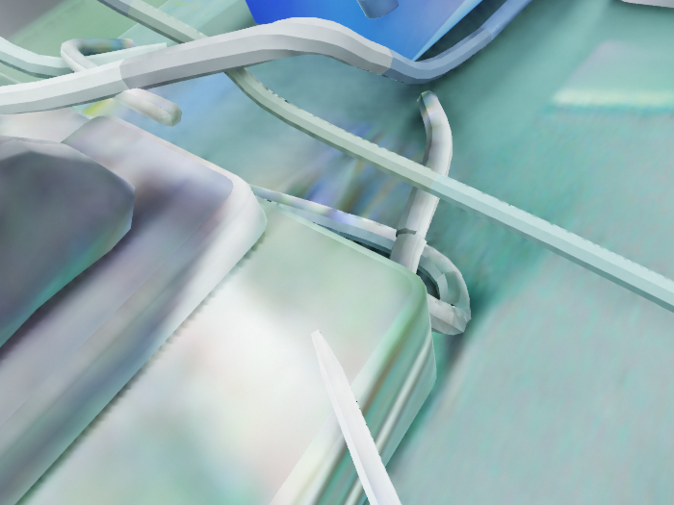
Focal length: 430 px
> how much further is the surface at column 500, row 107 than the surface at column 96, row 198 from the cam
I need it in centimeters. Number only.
8.1
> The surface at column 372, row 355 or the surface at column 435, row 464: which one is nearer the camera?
surface at column 372, row 355
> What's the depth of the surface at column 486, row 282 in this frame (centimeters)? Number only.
11.0
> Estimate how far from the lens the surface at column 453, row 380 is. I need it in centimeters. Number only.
9.8
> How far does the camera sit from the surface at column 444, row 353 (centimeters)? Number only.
10.2
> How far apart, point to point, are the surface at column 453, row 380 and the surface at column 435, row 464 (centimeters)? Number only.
1.8
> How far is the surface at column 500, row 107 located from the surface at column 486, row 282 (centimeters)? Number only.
6.8
